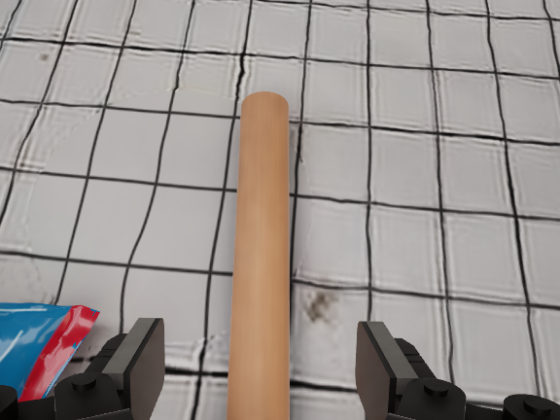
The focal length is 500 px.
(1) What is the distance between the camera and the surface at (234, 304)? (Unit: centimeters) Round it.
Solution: ~22 cm
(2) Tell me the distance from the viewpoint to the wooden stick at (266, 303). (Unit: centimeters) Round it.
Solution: ~22 cm
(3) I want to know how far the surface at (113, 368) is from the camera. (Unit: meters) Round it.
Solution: ~0.11 m
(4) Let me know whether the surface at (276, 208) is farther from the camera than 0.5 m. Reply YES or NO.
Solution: NO
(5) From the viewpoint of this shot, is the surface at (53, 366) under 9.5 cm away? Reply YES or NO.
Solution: NO
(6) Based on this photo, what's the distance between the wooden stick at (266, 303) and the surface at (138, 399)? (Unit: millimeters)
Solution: ~100 mm
